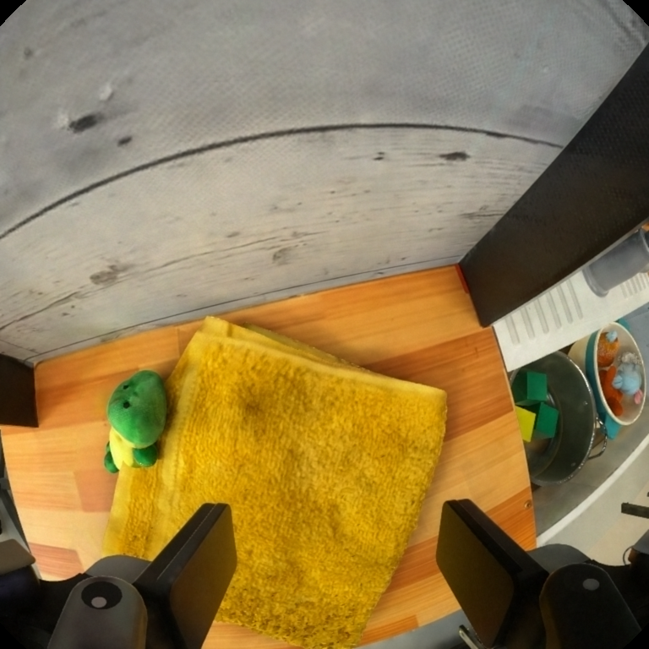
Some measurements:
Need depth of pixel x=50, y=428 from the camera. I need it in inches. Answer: 5.7
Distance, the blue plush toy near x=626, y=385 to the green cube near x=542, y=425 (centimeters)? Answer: 14.3
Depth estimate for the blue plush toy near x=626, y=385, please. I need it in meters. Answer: 0.226
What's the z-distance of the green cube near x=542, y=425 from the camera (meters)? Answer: 0.236
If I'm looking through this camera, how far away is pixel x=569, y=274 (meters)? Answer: 0.108
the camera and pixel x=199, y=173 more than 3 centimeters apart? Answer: yes
